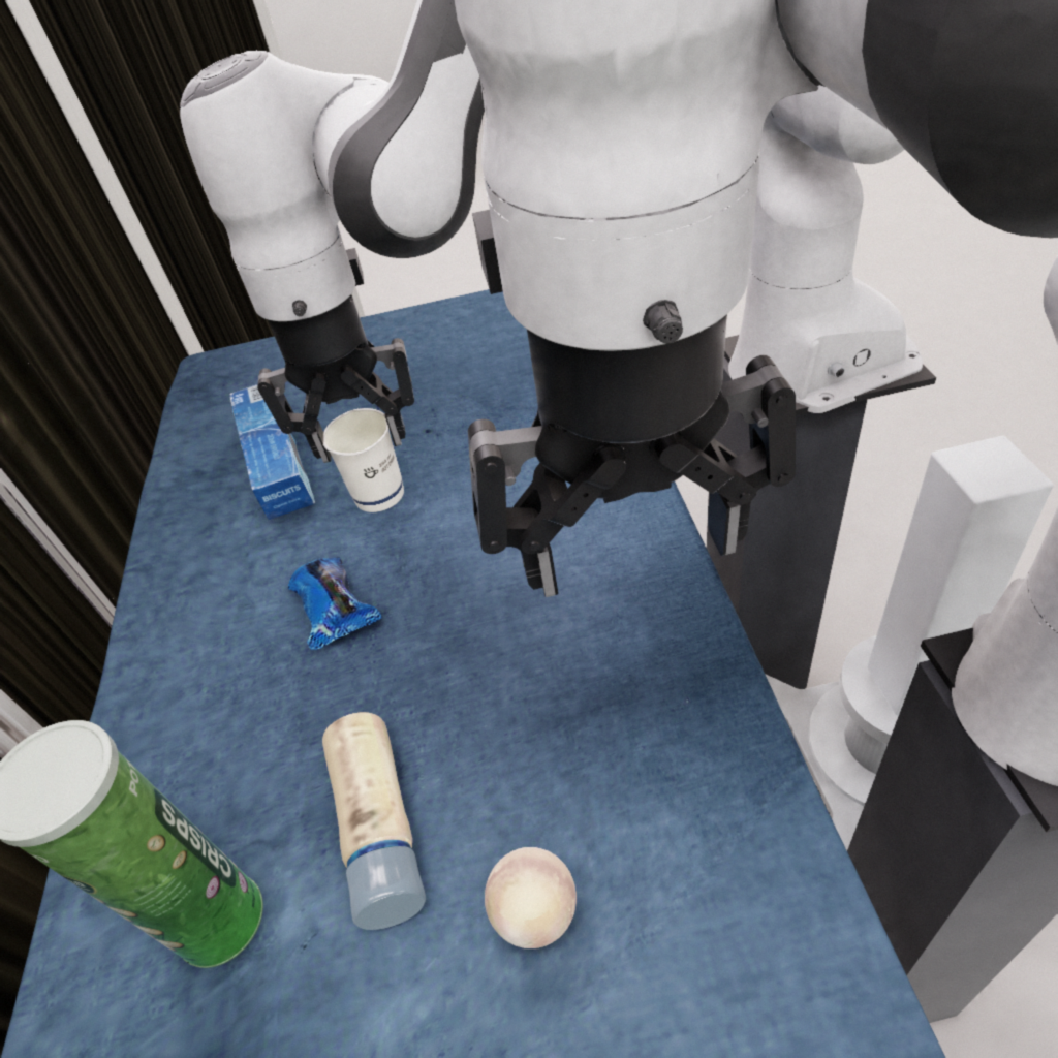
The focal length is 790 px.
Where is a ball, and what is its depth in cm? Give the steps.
Location: (540, 898)
Edges: (484, 897), (576, 897)
Size in pixels = 576 - 484 = 92 px
Physical size ≈ 6.3 cm
Distance from the camera = focal length * physical size / size in pixels = 790 * 6.3 / 92 = 54.1 cm
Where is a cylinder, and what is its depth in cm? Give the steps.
Location: (359, 757)
Edges: (333, 794), (397, 779)
Size in pixels = sqrt((397 - 333)^2 + (794 - 779)^2) = 66 px
Physical size ≈ 5.0 cm
Distance from the camera = focal length * physical size / size in pixels = 790 * 5.0 / 66 = 59.8 cm
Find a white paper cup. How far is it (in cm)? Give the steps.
Location: (349, 446)
Edges: (349, 411), (375, 512)
Size in pixels = sqrt((375 - 349)^2 + (512 - 411)^2) = 104 px
Physical size ≈ 10.6 cm
Distance from the camera = focal length * physical size / size in pixels = 790 * 10.6 / 104 = 80.5 cm
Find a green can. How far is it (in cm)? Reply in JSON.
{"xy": [135, 830], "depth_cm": 46.3}
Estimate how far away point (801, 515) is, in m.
1.073
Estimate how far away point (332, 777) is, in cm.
63.3
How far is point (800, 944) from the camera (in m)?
0.542
